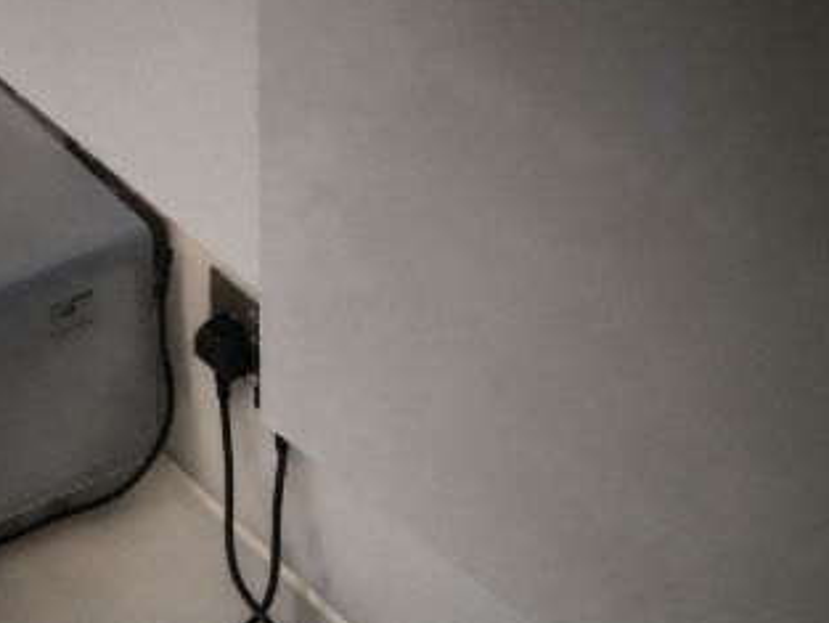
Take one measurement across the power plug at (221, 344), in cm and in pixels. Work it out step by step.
True size ≈ 5.2 cm
Edge pixels: (209, 318), (238, 378)
Size in pixels = √((238 − 209)² + (378 − 318)²) = 67 px
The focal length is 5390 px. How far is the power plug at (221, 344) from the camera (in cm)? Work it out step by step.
Distance = focal length × true size / size in pixels = 5390 × 5.2 / 67 = 418.3 cm
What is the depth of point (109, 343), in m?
4.29
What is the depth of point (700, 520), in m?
3.10
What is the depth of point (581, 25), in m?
3.00
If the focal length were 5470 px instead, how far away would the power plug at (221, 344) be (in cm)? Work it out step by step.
Distance = focal length × true size / size in pixels = 5470 × 5.2 / 67 = 424.5 cm
